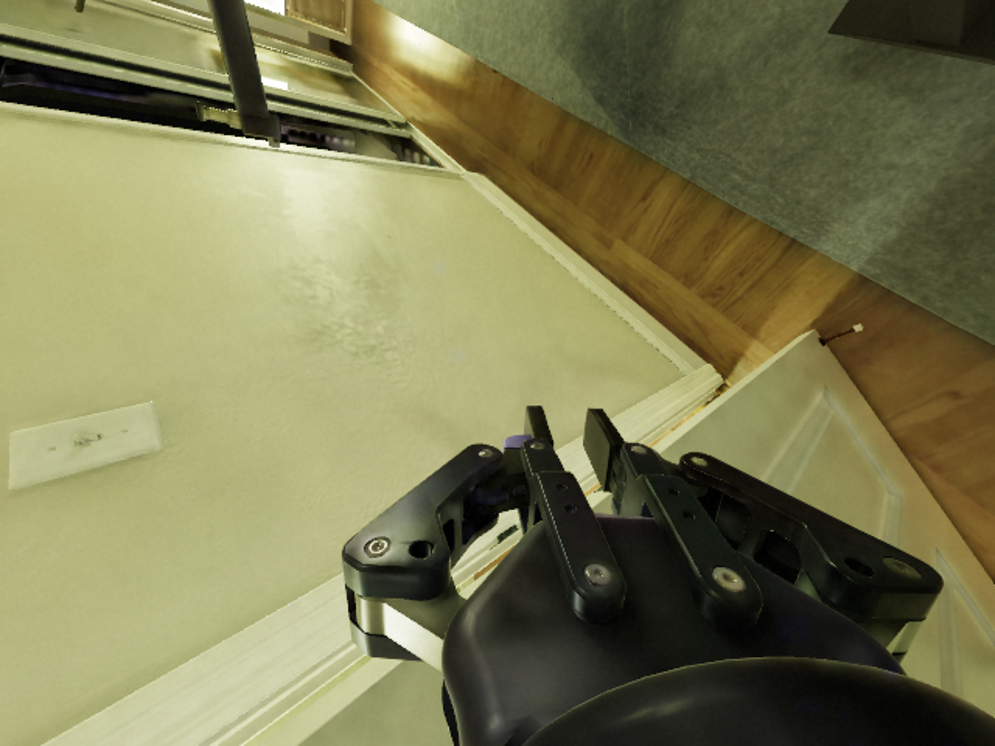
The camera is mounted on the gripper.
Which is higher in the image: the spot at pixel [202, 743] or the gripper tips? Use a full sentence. The gripper tips are higher in the image.
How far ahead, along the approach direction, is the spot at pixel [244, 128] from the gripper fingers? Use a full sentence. Depth-wise, along the approach, the spot at pixel [244, 128] lies in front of the fingers by 23.1 centimeters.
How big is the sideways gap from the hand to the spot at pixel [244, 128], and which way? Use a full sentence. Compared with the fingertips, the spot at pixel [244, 128] sits off to the side by 27.3 centimeters left.
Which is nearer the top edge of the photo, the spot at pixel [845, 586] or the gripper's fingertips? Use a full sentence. The gripper's fingertips are closer to the top edge than the spot at pixel [845, 586].
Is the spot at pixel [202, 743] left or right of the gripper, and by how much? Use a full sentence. The horizontal offset in the image from the tool tip to the spot at pixel [202, 743] is 29.3 centimeters left.
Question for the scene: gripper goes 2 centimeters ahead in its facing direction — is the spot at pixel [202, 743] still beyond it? Yes
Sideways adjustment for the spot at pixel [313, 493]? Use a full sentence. The left/right gap between the gripper fingers and the spot at pixel [313, 493] measures 28.4 centimeters left.
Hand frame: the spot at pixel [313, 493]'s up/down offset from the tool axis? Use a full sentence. According to the wrist camera, the spot at pixel [313, 493] sits relative to the claw's center line at 22.4 centimeters down.
